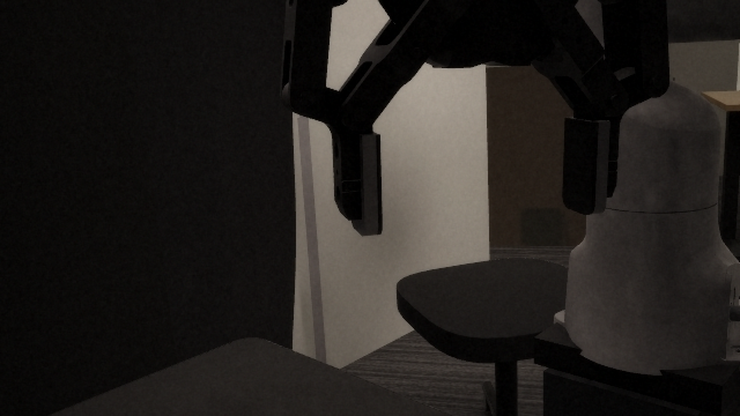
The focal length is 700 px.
(1) Estimate how far point [490, 276] lies from the seat @ [485, 295] in the physical scene.
Solution: 0.13 m
(2) Next, the distance between point [337, 379] and point [596, 2].
Solution: 0.41 m
(3) Out of point [482, 333] and the seat @ [485, 295], which one is the farther away?
Solution: the seat @ [485, 295]
(4) Need depth of point [600, 391] from the camera.
Solution: 0.63 m
